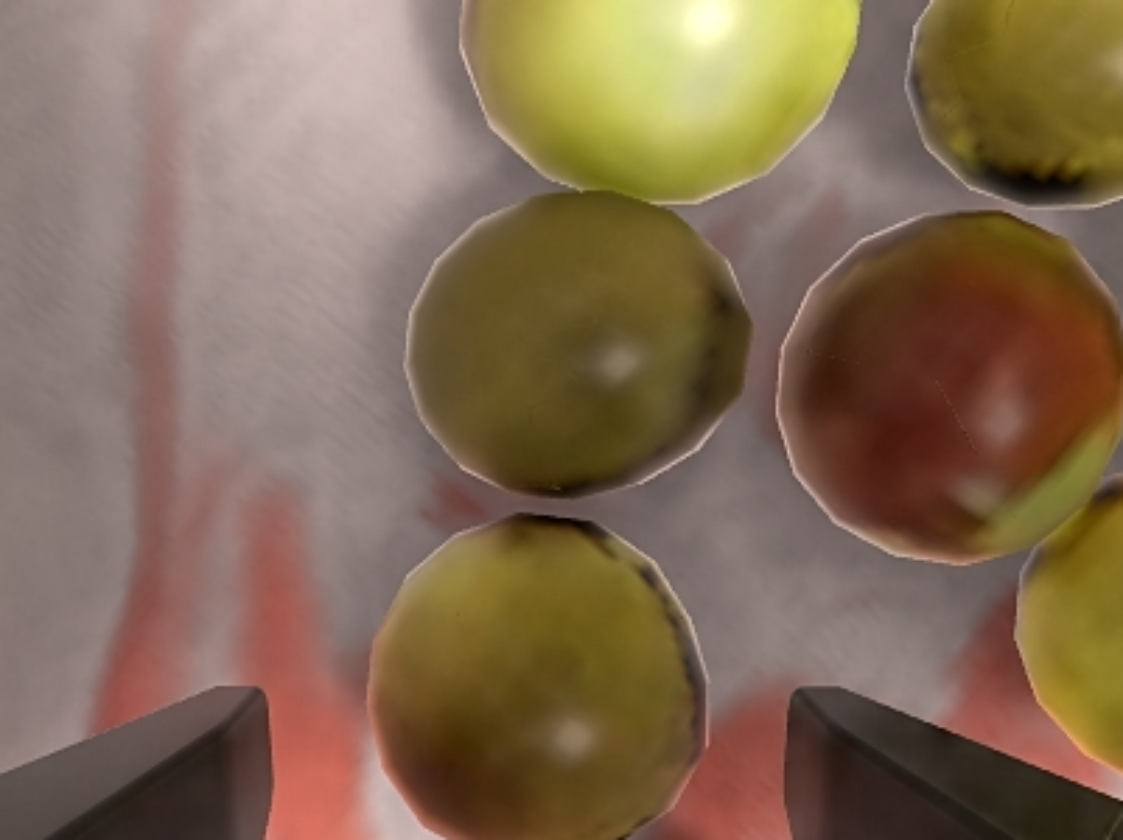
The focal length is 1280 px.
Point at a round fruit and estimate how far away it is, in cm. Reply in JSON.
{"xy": [586, 698], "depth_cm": 10.6}
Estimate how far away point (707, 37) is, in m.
0.10
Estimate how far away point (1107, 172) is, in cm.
11.5
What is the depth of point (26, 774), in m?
0.08
